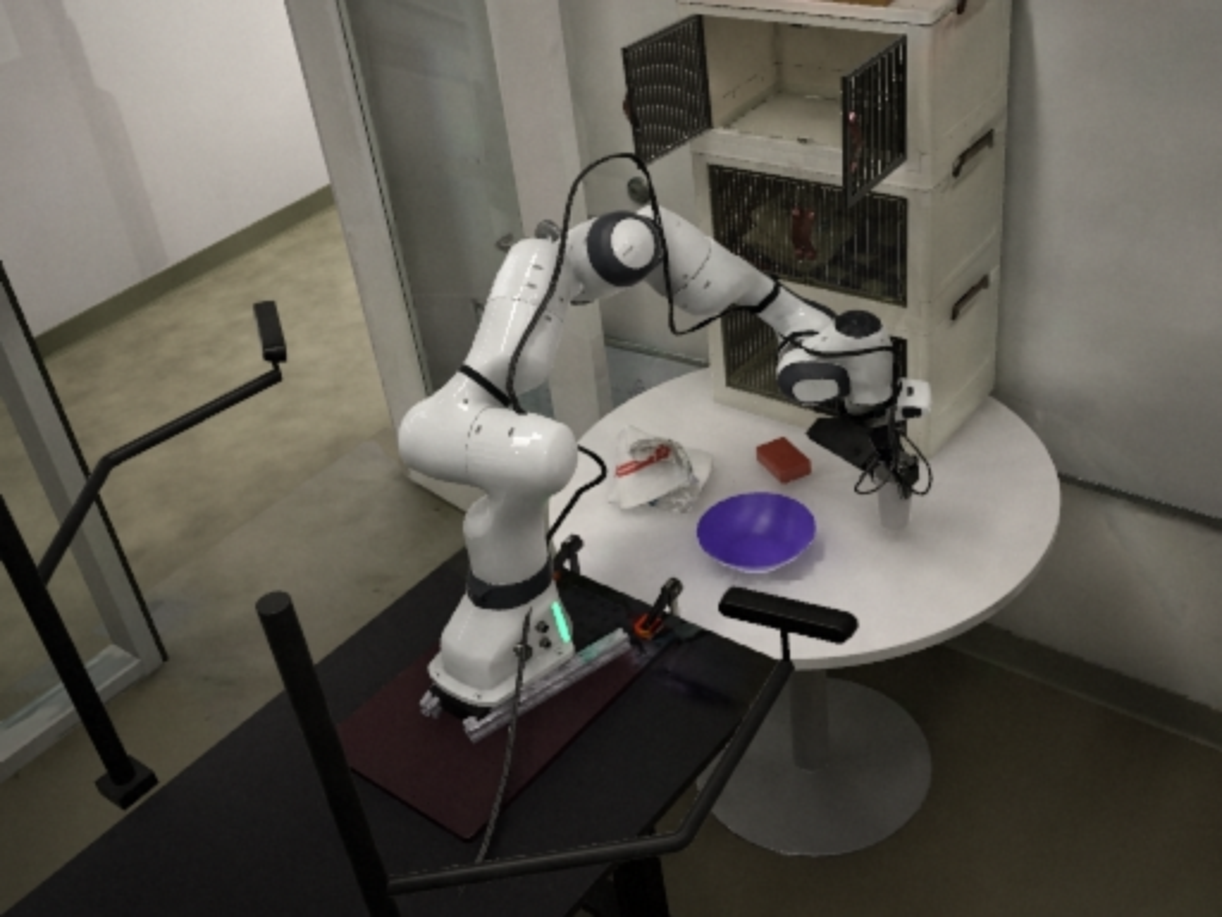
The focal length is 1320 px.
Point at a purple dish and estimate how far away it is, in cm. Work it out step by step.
Pixel: (772, 543)
Edges: (696, 532), (815, 532)
Span in pixels = 815 − 696 = 119 px
Actual span ≈ 20.0 cm
Depth = focal length × actual span / span in pixels = 1320 × 20.0 / 119 = 221.8 cm
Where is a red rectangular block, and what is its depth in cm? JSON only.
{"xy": [781, 450], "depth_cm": 243.8}
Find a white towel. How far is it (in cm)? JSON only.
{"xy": [671, 464], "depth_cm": 235.8}
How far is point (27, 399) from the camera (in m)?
2.848
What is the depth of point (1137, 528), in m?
2.576
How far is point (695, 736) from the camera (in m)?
1.819
